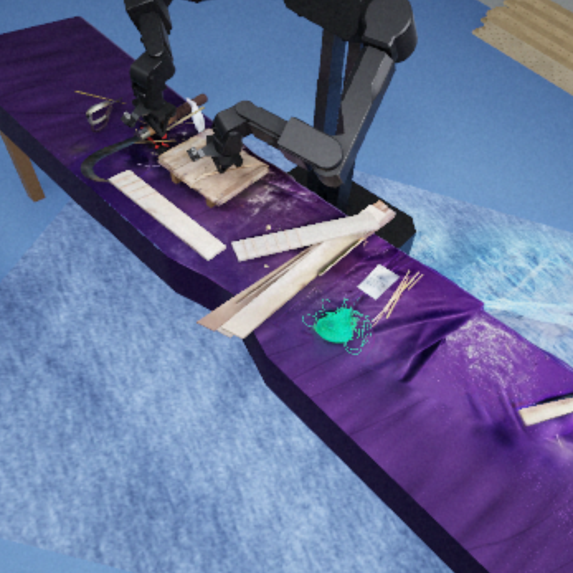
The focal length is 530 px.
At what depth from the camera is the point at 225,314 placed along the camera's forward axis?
57.49 inches

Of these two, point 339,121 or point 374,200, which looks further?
point 374,200

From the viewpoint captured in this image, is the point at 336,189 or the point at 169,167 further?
the point at 336,189

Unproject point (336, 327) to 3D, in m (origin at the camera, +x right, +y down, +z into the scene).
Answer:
(0.131, 0.107, 1.421)

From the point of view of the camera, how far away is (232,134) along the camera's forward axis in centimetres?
149.5

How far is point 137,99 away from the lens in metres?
1.64

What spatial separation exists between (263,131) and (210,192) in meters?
0.29

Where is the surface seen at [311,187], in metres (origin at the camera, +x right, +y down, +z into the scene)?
(0.099, -0.370, 2.098)

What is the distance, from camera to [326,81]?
1782mm

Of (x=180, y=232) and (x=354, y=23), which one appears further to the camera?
(x=180, y=232)

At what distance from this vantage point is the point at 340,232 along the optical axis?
164.5 cm

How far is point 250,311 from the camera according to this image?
1.46m

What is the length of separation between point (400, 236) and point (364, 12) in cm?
94.1

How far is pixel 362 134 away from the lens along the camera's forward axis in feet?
4.65

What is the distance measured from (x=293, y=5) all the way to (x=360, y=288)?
763 mm

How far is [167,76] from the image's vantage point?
1.58 meters

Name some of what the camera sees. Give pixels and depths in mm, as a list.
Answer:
- pale wooden board (139, 187): 1749 mm
- long flat strip (210, 319): 1449 mm

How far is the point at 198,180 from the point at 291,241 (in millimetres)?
328
